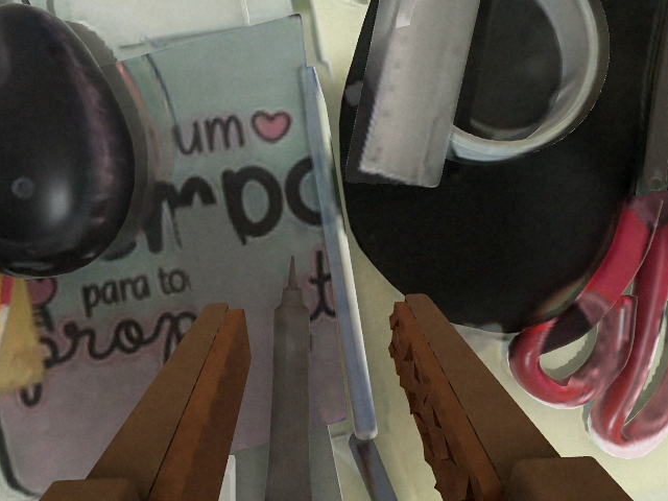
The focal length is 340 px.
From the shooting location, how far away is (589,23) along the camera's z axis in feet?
0.475

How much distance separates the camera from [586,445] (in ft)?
0.554

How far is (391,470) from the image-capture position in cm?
15.7

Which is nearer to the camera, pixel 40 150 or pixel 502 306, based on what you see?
pixel 40 150

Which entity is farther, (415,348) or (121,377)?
(121,377)

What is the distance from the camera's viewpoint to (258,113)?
0.145 metres

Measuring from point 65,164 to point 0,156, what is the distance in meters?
0.019

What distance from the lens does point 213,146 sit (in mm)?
144

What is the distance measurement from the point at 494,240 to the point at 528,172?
35 millimetres

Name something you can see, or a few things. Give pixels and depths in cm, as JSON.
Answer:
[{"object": "tape roll", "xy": [569, 109], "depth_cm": 14.6}, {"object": "long blue-grey stick", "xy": [340, 276], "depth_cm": 14.4}, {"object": "red handled scissors", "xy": [645, 231], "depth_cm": 15.3}, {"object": "silver ruler", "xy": [395, 72], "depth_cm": 13.2}, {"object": "pointed cylinder", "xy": [288, 399], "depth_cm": 13.7}]

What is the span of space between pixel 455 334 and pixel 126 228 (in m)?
0.141

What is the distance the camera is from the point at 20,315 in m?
0.136

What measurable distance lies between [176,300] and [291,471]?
0.290 ft

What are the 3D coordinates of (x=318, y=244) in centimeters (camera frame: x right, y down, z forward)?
(-0.7, -0.2, 14.9)

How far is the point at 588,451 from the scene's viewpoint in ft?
0.555

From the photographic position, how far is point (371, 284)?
0.155 m

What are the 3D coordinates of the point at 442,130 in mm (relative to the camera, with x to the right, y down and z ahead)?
(41, -46, 131)
